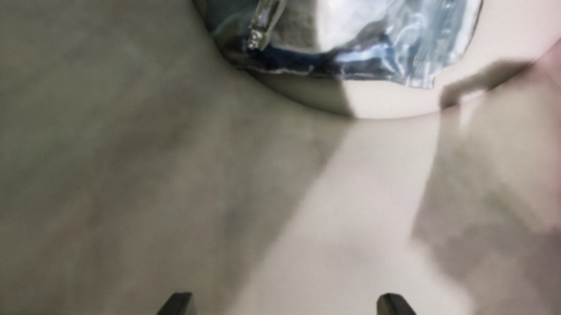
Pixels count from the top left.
Q: How much more forward travel do the fingers need to be level with the spot at pixel (143,31)?
A: 16 centimeters.
Q: How far does the hand need to go straight ahead to be even with the spot at pixel (9,192)?
A: 5 centimeters.
Q: how far to the spot at pixel (436,17) from the fingertips
A: 21 centimeters.
Q: Does reaching the spot at pixel (143,31) mean moving the hand left or right?
A: Left.
Q: Where does the spot at pixel (9,192) sit laterally compared with the fingertips?
A: Left by 10 centimeters.
